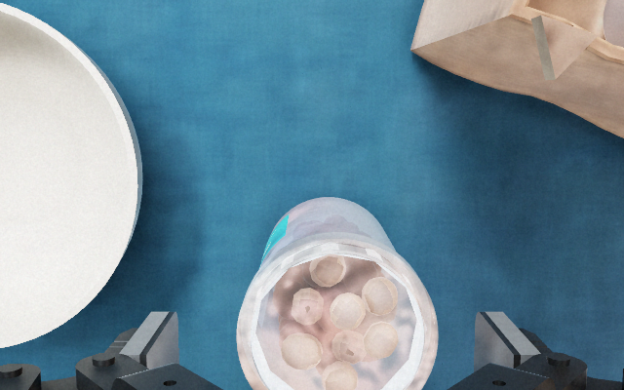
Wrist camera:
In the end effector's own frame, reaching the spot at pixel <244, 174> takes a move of 3 centimeters to the left, 4 centimeters up and 9 centimeters forward.
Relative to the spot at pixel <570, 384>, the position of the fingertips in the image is higher.
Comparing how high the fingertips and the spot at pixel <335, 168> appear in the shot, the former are lower.
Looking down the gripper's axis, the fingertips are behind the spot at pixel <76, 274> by 7 centimeters.
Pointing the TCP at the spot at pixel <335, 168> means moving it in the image up.
